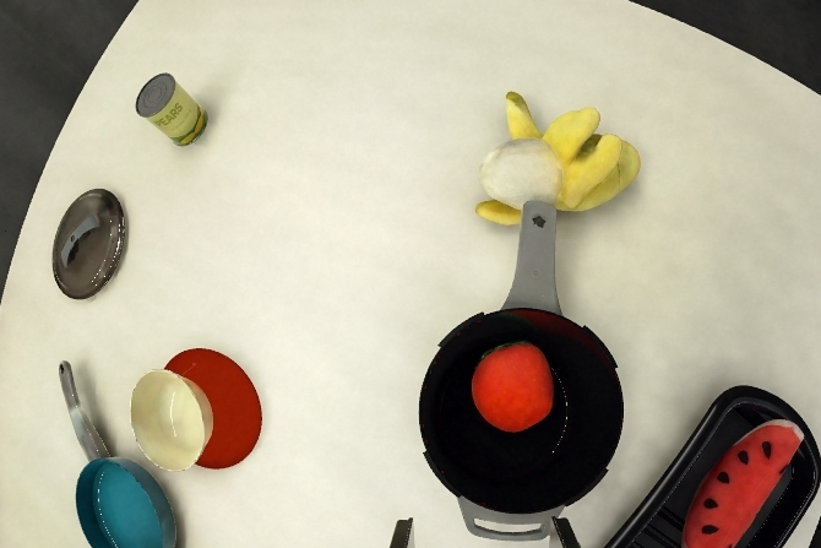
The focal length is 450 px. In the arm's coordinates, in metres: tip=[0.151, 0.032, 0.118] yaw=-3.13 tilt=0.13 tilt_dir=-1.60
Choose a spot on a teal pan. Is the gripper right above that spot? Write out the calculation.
Teal pan: pixel (131, 515)
Going straight down, the gripper lands at: (478, 502)
Offset right in the image ≈ -0.312 m
Offset up in the image ≈ -0.083 m
Image right, in the arm's axes = (cos(yaw), sin(yaw)) = (cos(-3.13), sin(-3.13)) = (-1.000, -0.012)
Image up, in the arm's axes = (-sin(yaw), cos(yaw)) = (0.012, -1.000)
Move = offset right * image right + offset up * image up = -0.312 * (-1.000, -0.012) + (-0.083) * (0.012, -1.000) = (0.311, 0.087) m
New position = tip + move = (0.151, 0.032) + (0.311, 0.087) = (0.462, 0.119) m
Length of the move = sqrt(0.311^2 + 0.087^2) = 0.323 m
Lined up (within 0.02 m)? 0.323 >= 0.02, so no
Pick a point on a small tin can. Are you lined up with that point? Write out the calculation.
Small tin can: pixel (185, 125)
Going straight down, the gripper lands at: (478, 502)
Offset right in the image ≈ -0.253 m
Offset up in the image ≈ 0.269 m
Image right, in the arm's axes = (cos(yaw), sin(yaw)) = (cos(-3.13), sin(-3.13)) = (-1.000, -0.012)
Image up, in the arm's axes = (-sin(yaw), cos(yaw)) = (0.012, -1.000)
Move = offset right * image right + offset up * image up = -0.253 * (-1.000, -0.012) + 0.269 * (0.012, -1.000) = (0.256, -0.266) m
New position = tip + move = (0.151, 0.032) + (0.256, -0.266) = (0.407, -0.234) m
Length of the move = sqrt(0.256^2 + (-0.266)^2) = 0.369 m
Lined up (within 0.02 m)? 0.369 >= 0.02, so no
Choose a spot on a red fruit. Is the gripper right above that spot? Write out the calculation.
Red fruit: pixel (522, 384)
Going straight down, the gripper lands at: (478, 502)
Offset right in the image ≈ 0.028 m
Offset up in the image ≈ 0.064 m
Image right, in the arm's axes = (cos(yaw), sin(yaw)) = (cos(-3.13), sin(-3.13)) = (-1.000, -0.012)
Image up, in the arm's axes = (-sin(yaw), cos(yaw)) = (0.012, -1.000)
Move = offset right * image right + offset up * image up = 0.028 * (-1.000, -0.012) + 0.064 * (0.012, -1.000) = (-0.027, -0.064) m
New position = tip + move = (0.151, 0.032) + (-0.027, -0.064) = (0.124, -0.032) m
Length of the move = sqrt((-0.027)^2 + (-0.064)^2) = 0.069 m
Lined up (within 0.02 m)? 0.069 >= 0.02, so no
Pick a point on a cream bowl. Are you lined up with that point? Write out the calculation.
Cream bowl: pixel (178, 443)
Going straight down, the gripper lands at: (478, 502)
Offset right in the image ≈ -0.241 m
Offset up in the image ≈ -0.001 m
Image right, in the arm's axes = (cos(yaw), sin(yaw)) = (cos(-3.13), sin(-3.13)) = (-1.000, -0.012)
Image up, in the arm's axes = (-sin(yaw), cos(yaw)) = (0.012, -1.000)
Move = offset right * image right + offset up * image up = -0.241 * (-1.000, -0.012) + (-0.001) * (0.012, -1.000) = (0.241, 0.004) m
New position = tip + move = (0.151, 0.032) + (0.241, 0.004) = (0.392, 0.036) m
Length of the move = sqrt(0.241^2 + 0.004^2) = 0.241 m
Lined up (within 0.02 m)? 0.241 >= 0.02, so no
